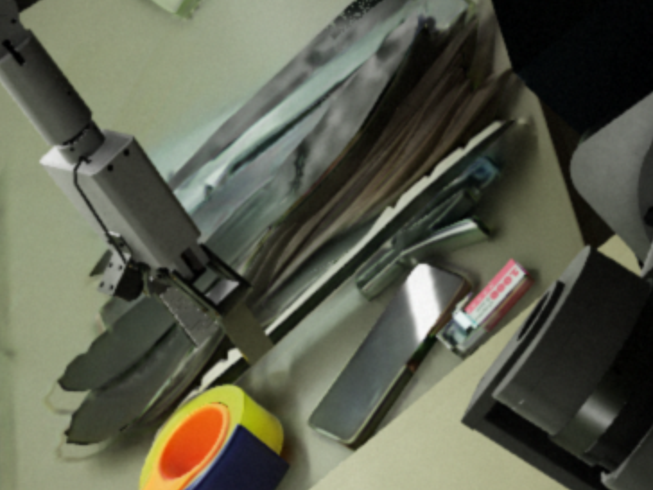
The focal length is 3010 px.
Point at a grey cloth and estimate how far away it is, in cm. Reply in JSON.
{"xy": [309, 167], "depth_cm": 250.8}
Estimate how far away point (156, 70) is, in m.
2.973
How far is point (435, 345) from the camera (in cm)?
233.4
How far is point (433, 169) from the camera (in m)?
2.444
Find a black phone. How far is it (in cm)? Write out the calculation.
Position in the image: (379, 390)
Edge pixels: (330, 439), (450, 271)
Span in pixels = sqrt((450 - 330)^2 + (439 - 271)^2) = 206 px
Real span: about 16.3 cm
Depth = focal length * real span / span in pixels = 3010 * 16.3 / 206 = 238.2 cm
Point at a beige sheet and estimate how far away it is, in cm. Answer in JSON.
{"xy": [409, 413], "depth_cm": 228.7}
